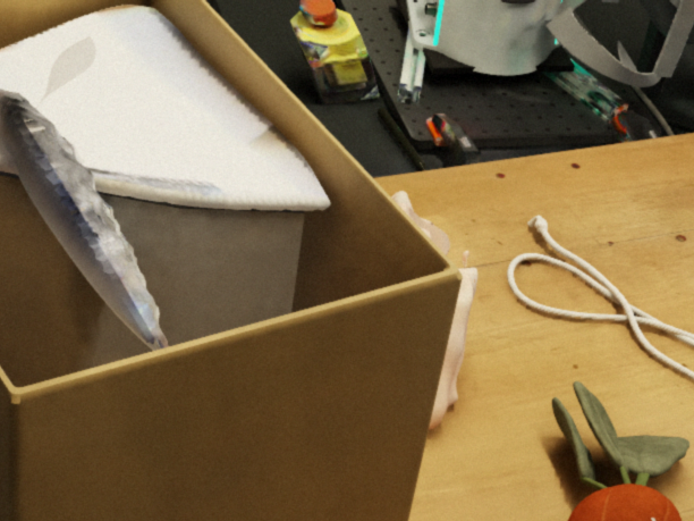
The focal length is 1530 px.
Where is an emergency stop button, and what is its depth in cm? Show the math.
Pixel: (339, 45)
Edges: (304, 61), (362, 41)
Size in pixels = sqrt((362 - 304)**2 + (61 - 41)**2) = 61 px
True size ~ 7.1 cm
Depth = focal length * true size / size in pixels = 1530 * 7.1 / 61 = 178.1 cm
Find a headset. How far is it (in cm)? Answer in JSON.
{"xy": [667, 16], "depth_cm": 171.8}
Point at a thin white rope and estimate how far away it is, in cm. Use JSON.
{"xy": [644, 320], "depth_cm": 127.4}
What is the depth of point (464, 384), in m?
1.202
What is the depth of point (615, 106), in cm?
175.4
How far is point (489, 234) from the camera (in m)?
1.358
